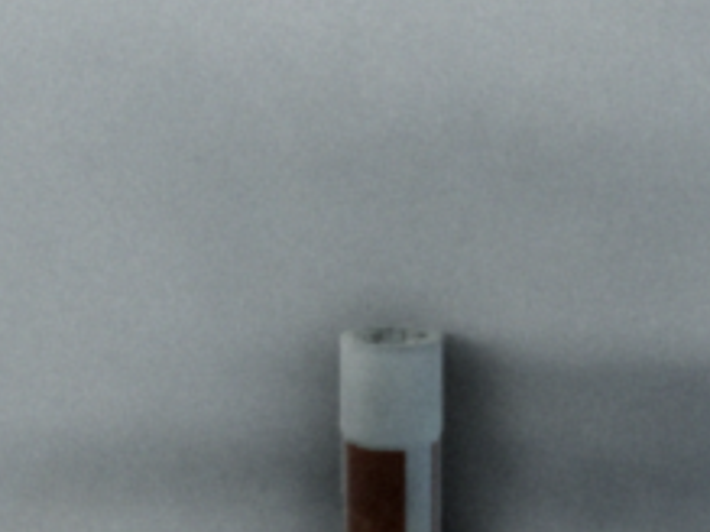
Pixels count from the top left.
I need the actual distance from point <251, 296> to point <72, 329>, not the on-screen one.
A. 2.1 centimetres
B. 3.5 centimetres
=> B.
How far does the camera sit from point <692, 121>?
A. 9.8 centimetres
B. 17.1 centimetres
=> B.
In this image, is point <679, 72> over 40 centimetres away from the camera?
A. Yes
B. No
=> B.
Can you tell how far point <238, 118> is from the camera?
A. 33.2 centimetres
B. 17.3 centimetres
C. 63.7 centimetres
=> B.
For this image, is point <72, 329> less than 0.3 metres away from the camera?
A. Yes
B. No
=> A.
